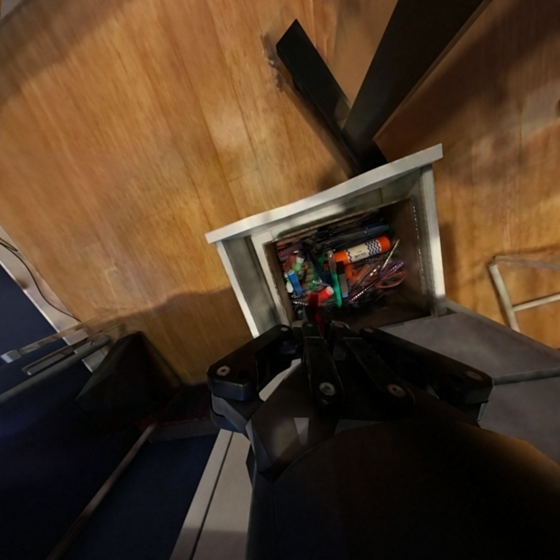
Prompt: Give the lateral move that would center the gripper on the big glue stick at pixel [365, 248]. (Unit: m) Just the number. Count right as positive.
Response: +0.117

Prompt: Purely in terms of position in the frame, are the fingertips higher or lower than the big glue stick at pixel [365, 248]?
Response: lower

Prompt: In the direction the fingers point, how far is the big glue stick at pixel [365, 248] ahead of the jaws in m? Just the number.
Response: 0.155

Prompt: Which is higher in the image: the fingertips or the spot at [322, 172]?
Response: the spot at [322, 172]

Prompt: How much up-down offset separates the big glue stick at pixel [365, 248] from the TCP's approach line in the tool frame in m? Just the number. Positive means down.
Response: -0.058

